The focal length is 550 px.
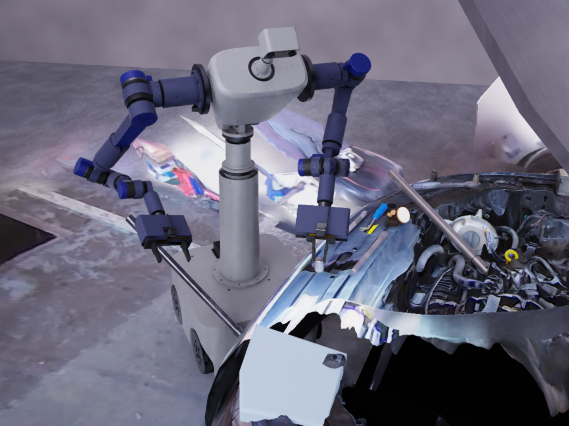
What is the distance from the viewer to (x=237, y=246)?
2.333m

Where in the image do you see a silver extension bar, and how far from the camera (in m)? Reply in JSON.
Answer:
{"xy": [383, 236], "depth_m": 1.734}

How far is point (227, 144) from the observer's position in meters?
2.162

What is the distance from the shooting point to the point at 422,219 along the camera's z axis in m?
1.959

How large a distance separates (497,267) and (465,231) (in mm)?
188

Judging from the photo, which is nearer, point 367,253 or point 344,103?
point 367,253

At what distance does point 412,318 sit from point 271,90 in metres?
0.888

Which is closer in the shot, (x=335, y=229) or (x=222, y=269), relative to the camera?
(x=335, y=229)

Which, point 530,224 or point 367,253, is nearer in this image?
point 367,253

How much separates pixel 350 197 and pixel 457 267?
1422 millimetres

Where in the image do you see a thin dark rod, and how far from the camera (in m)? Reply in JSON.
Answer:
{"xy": [231, 324], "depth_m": 2.136}

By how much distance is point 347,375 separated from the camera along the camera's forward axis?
4.331 feet

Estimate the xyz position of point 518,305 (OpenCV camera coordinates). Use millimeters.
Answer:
(666, 265, 1580)

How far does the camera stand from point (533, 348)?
130.3cm

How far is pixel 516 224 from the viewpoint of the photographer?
209.7cm

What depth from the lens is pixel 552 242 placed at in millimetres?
1987

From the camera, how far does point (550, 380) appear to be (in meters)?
1.298

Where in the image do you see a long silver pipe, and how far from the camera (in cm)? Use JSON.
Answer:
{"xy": [434, 218], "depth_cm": 190.9}

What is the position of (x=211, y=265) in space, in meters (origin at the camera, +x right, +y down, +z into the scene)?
(-0.334, 0.240, 2.533)

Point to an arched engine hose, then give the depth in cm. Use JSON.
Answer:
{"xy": [429, 250], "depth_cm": 183.2}

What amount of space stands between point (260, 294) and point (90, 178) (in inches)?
33.34
